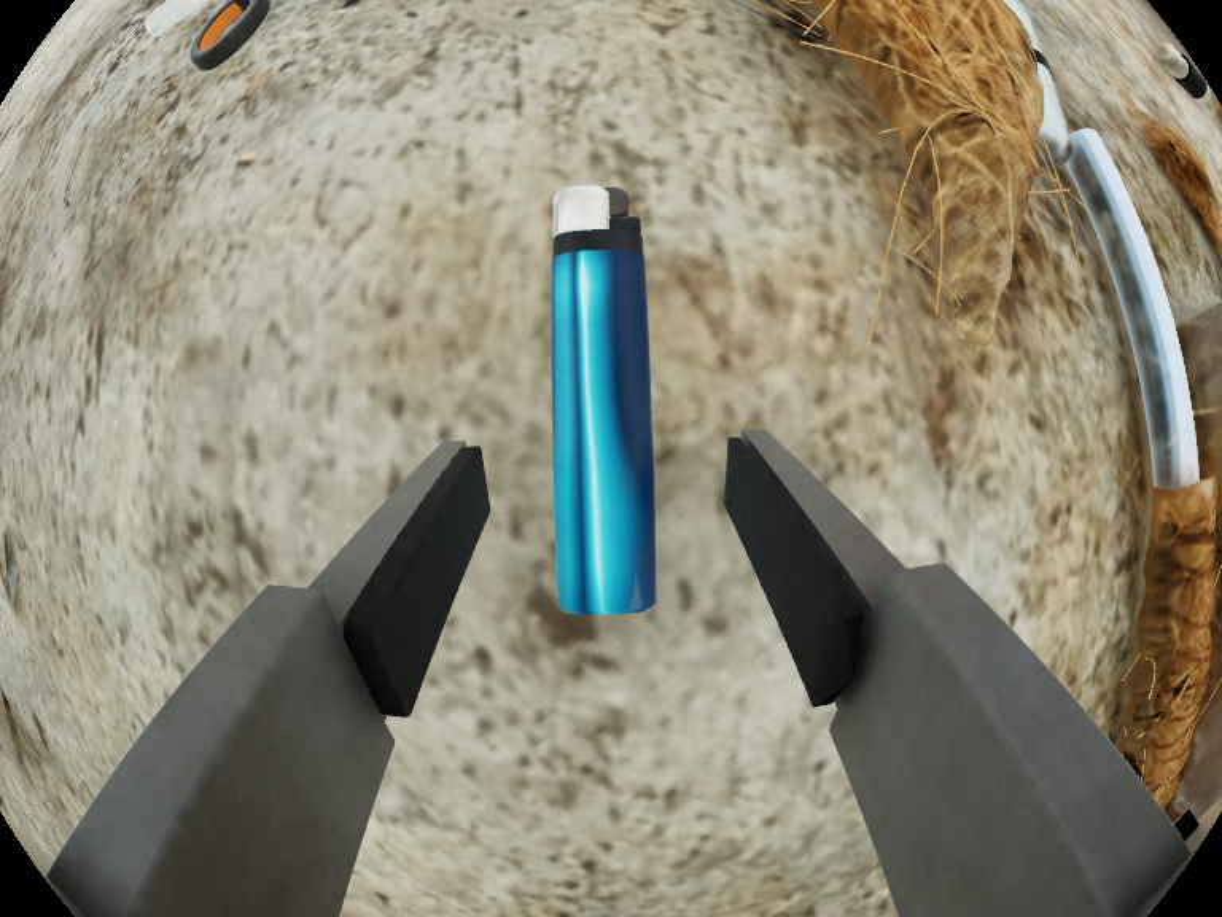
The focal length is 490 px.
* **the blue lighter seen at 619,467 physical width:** 1.7 cm
